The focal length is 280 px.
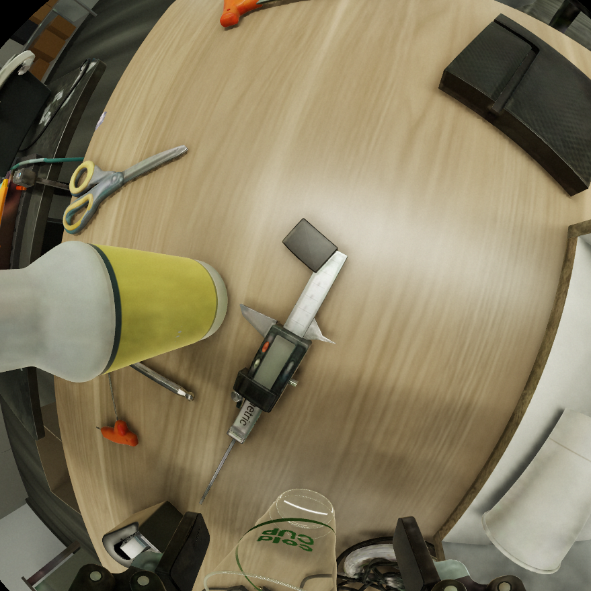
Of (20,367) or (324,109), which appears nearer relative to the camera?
(20,367)

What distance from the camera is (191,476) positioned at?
23.9 centimetres

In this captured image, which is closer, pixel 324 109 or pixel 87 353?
pixel 87 353

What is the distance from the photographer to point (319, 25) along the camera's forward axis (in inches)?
7.70

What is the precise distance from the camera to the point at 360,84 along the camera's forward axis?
0.623 ft

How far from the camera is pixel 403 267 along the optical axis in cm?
18.8

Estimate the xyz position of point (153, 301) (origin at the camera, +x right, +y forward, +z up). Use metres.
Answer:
(-0.072, 0.131, -0.002)

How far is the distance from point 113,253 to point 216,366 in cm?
13.5

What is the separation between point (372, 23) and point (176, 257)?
291mm

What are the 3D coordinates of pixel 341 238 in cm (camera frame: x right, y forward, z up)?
(3.2, 19.8, 4.1)

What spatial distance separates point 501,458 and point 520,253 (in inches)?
6.37

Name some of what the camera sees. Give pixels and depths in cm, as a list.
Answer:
- scissors [109,179]: 24.0 cm
- white cup [548,487]: 10.0 cm
- clear plastic cup [270,557]: 11.9 cm
- digital caliper [271,353]: 19.6 cm
- spray bottle [80,329]: 9.1 cm
- black grooved board [535,90]: 12.9 cm

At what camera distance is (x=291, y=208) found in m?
0.21

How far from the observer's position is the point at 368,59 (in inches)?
7.36

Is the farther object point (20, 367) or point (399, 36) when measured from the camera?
point (399, 36)

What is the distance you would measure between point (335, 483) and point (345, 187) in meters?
0.24

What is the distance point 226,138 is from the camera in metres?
0.22

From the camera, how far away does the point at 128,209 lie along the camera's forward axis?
0.808 feet
